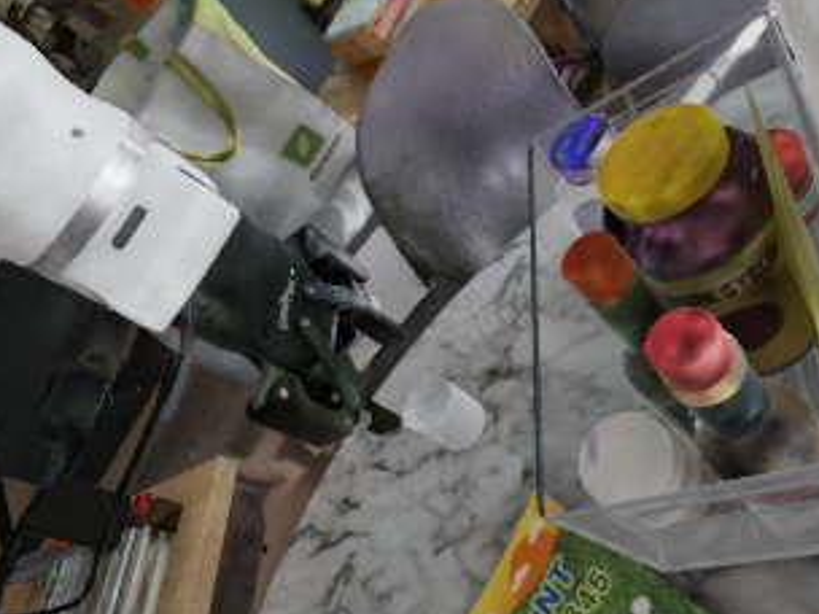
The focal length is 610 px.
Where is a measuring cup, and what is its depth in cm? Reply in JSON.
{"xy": [451, 418], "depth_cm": 45.5}
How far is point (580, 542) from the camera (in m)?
0.368
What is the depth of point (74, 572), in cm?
83.1
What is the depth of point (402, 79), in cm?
80.5
